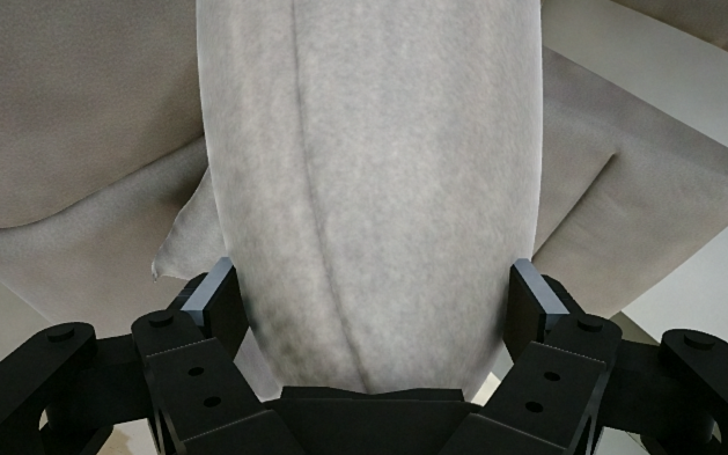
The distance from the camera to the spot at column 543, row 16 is 1.318 meters.
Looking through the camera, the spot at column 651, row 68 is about 1.193 meters away.
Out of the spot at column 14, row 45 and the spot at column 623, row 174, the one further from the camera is the spot at column 623, row 174.
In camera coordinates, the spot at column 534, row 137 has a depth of 0.158 meters.
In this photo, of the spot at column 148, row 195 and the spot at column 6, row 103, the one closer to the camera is the spot at column 6, row 103.
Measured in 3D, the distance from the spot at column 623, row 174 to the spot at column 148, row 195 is 0.692 meters.
